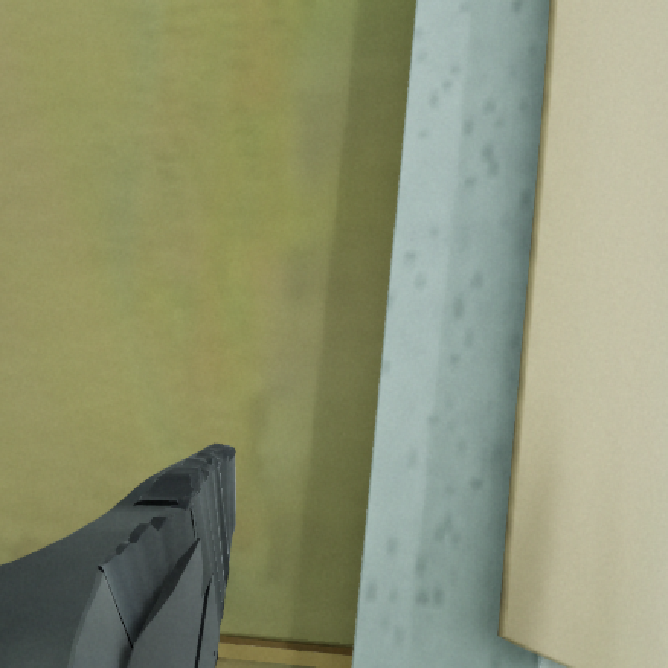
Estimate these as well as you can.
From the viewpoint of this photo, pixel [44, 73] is 32 cm away.
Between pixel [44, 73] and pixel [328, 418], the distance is 11 cm.
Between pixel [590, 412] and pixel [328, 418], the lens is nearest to pixel [590, 412].
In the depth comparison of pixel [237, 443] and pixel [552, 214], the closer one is pixel [552, 214].
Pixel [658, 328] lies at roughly 26 cm from the camera.
